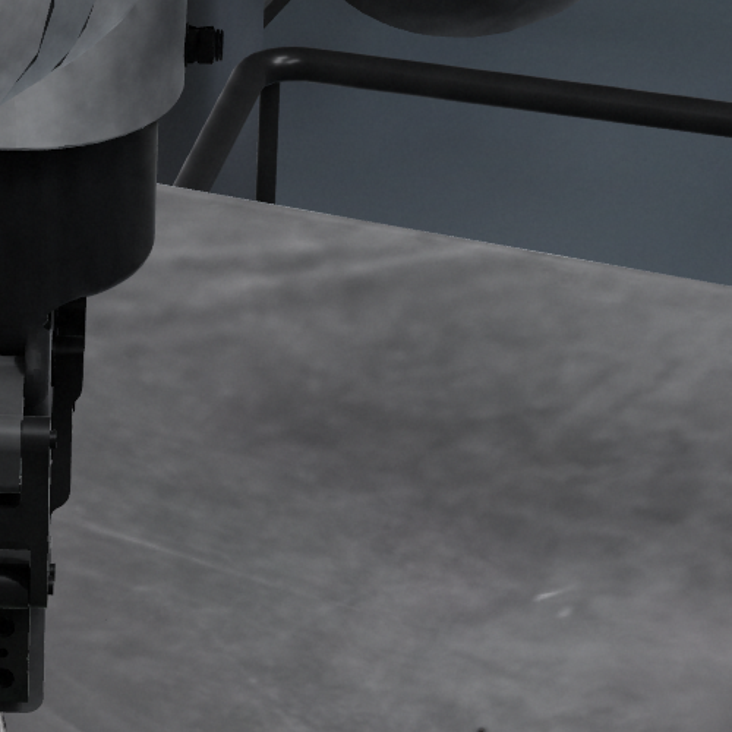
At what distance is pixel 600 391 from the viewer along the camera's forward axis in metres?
2.051

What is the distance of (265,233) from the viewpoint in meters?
2.170

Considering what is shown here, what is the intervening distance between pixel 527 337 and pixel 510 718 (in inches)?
12.00

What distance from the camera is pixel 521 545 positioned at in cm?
193.3

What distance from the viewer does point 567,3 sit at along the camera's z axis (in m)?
1.280

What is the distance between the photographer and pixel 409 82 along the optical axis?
2.942 metres

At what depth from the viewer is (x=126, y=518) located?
1939 millimetres

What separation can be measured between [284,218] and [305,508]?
0.851 feet

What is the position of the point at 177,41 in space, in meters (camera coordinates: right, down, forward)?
(-0.048, -0.083, 1.344)

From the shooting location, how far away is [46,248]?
134.4 centimetres

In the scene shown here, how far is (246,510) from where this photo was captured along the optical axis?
1.949m

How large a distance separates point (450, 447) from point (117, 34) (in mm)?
700

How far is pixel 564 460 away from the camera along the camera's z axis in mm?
1996

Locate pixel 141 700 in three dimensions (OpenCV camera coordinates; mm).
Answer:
(-78, 117, 1818)

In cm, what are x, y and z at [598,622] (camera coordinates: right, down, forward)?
(8.4, 9.3, 188.2)
